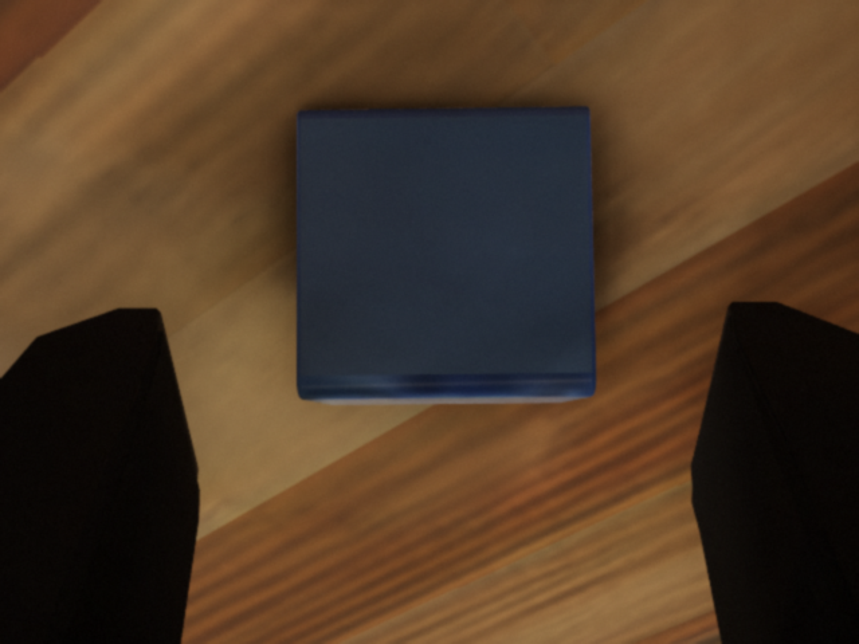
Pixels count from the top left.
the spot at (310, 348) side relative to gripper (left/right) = Left
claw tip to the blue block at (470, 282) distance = 1.1 centimetres
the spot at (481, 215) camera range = 9.7 centimetres
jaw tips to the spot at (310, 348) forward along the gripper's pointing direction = 0.6 centimetres
